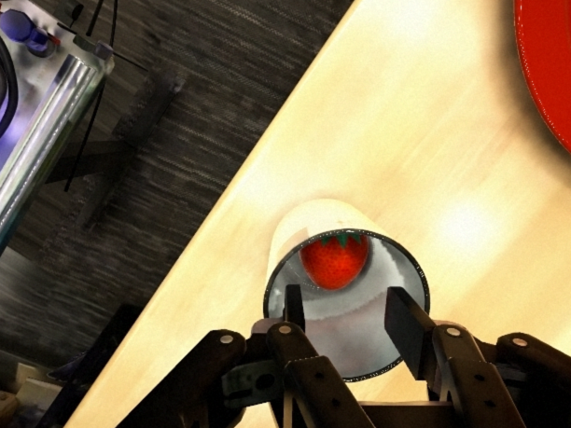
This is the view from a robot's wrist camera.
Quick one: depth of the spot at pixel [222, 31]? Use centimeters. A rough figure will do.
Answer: about 112 cm
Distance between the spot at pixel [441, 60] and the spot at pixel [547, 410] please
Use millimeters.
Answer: about 196 mm
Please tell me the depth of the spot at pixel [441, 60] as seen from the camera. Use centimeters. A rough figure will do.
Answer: about 23 cm
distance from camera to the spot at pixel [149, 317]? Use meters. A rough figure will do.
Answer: about 0.26 m
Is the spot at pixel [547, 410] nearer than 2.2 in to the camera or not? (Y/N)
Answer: N
